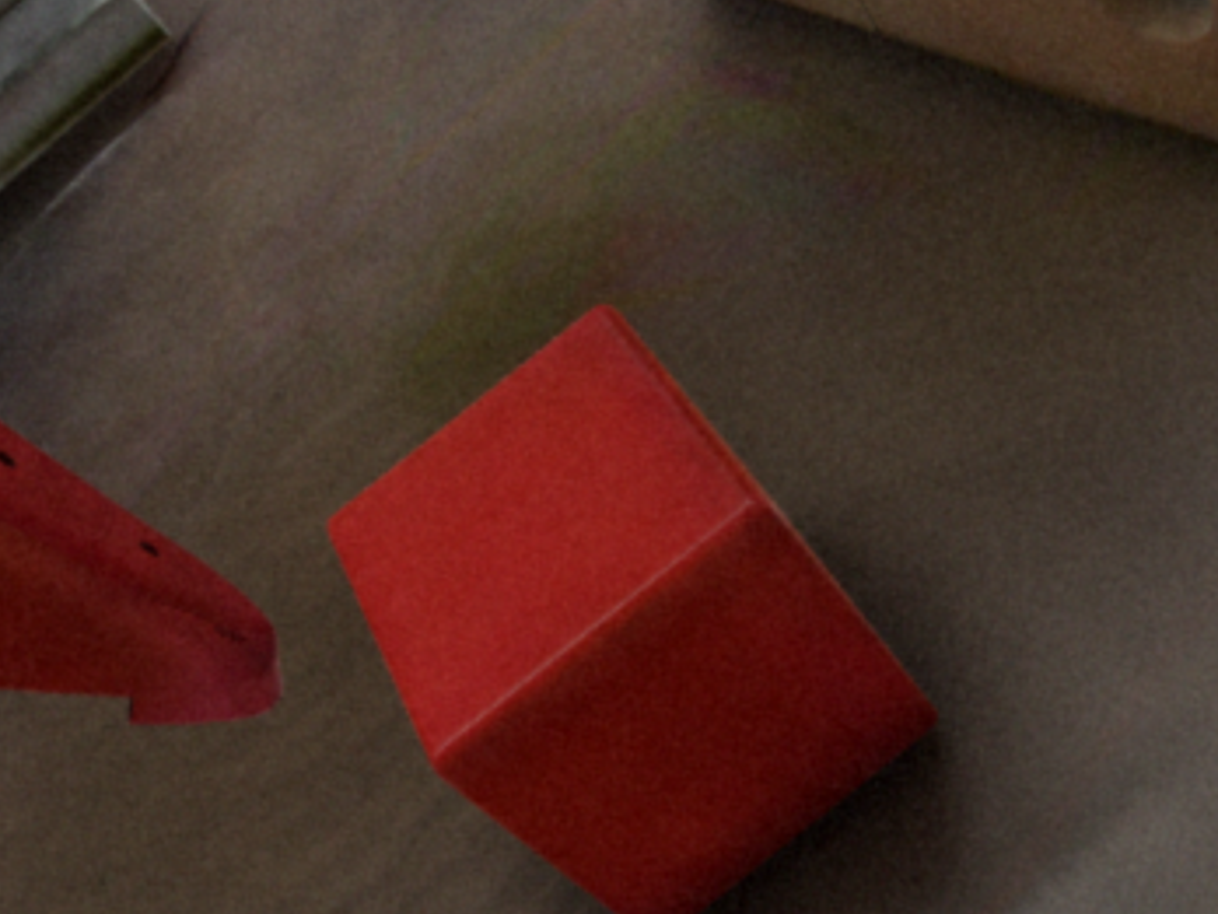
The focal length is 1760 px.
est. length of the red cube at pixel x=691, y=740 (centimetres): 5.2
width across the red cube at pixel x=691, y=740 (centimetres): 3.6
